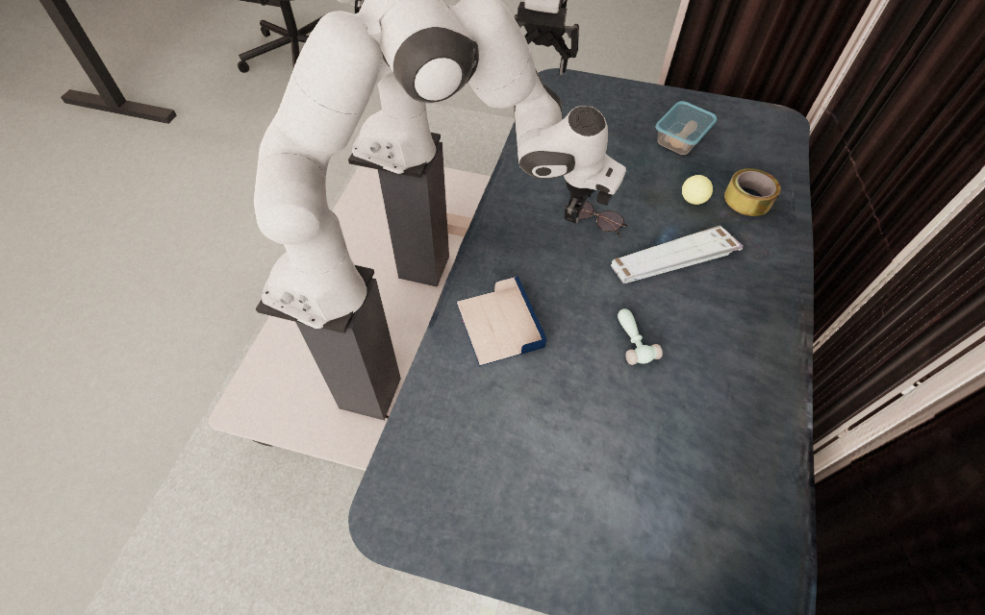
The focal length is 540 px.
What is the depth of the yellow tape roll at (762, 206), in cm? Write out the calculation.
Actual size: about 12.9 cm
Opposite edges: (741, 214), (763, 171)
Size in pixels = sqrt((763 - 741)^2 + (214 - 171)^2) = 48 px
Depth = focal length * actual size / size in pixels = 540 * 12.9 / 48 = 145.1 cm
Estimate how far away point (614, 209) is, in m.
1.38
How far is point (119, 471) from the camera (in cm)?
171.9
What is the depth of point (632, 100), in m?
1.64
